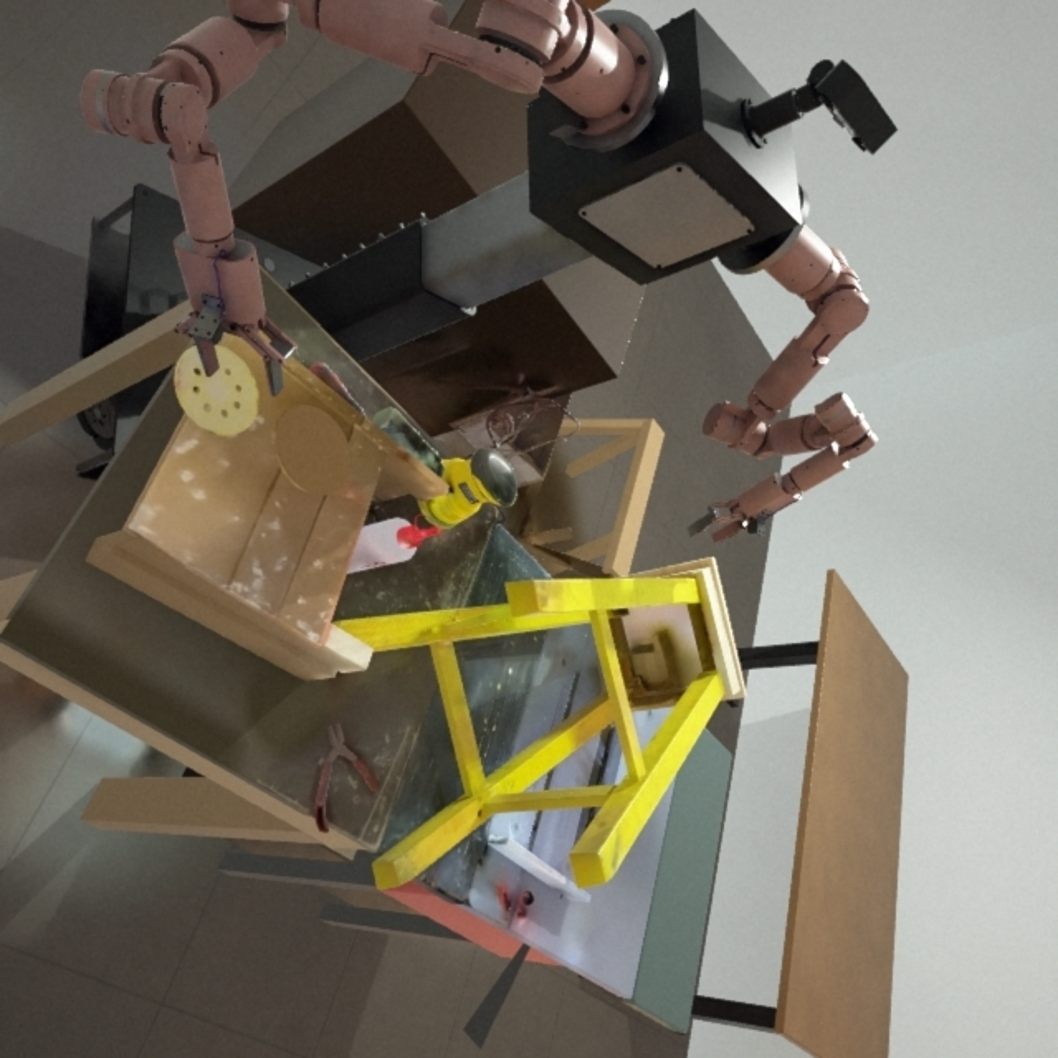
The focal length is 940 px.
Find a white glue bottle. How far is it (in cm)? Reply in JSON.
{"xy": [371, 538], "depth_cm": 129.5}
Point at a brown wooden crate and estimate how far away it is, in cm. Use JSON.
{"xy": [194, 523], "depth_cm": 111.5}
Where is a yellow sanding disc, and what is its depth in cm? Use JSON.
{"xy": [210, 394], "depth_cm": 115.9}
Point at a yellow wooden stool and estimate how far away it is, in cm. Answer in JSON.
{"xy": [655, 660], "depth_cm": 188.7}
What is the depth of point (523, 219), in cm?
145.2
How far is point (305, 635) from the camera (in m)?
1.208
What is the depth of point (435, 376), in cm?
249.3
